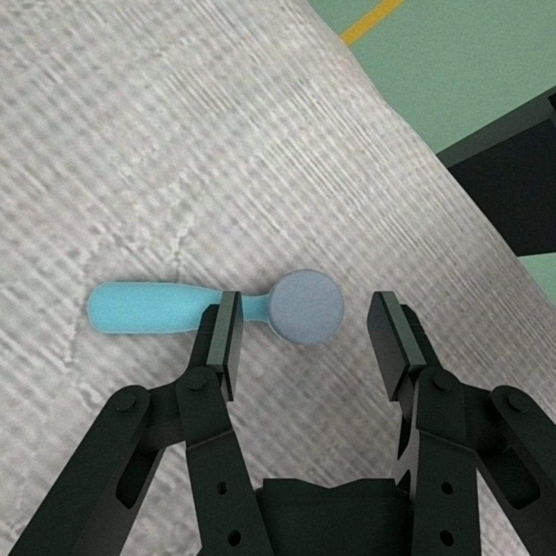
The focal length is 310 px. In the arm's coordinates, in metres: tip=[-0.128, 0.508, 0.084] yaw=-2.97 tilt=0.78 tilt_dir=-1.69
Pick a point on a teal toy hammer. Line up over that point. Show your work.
Teal toy hammer: at (127, 314)
Going straight down, the gripper lands at: (302, 310)
Offset right in the image ≈ -0.075 m
Offset up in the image ≈ -0.002 m
Image right, in the arm's axes = (cos(yaw), sin(yaw)) = (cos(-2.97), sin(-2.97)) = (-0.985, -0.171)
Image up, in the arm's axes = (-sin(yaw), cos(yaw)) = (0.171, -0.985)
Move = offset right × image right + offset up × image up = -0.075 × (-0.985, -0.171) + (-0.002) × (0.171, -0.985) = (0.074, 0.015) m
New position = tip + move = (-0.128, 0.508) + (0.074, 0.015) = (-0.054, 0.523) m
Length of the move = √(0.074² + 0.015²) = 0.076 m
Lined up already (within 0.02 m)? 0.076 ≥ 0.02, so no
